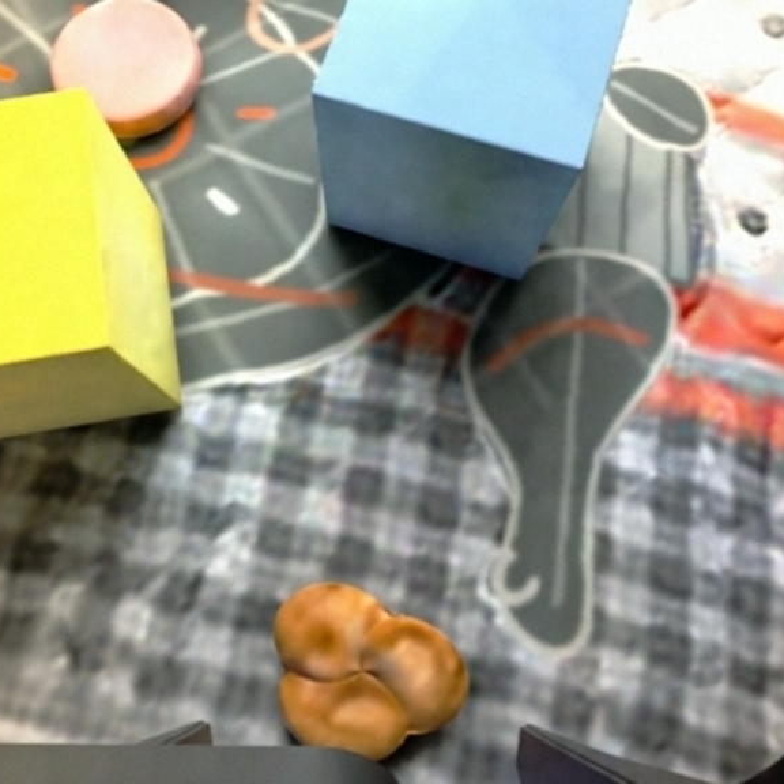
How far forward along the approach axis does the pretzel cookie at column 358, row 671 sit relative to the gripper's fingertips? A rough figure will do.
2 centimeters.
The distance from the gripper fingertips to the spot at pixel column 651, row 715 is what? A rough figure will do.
About 8 centimeters.
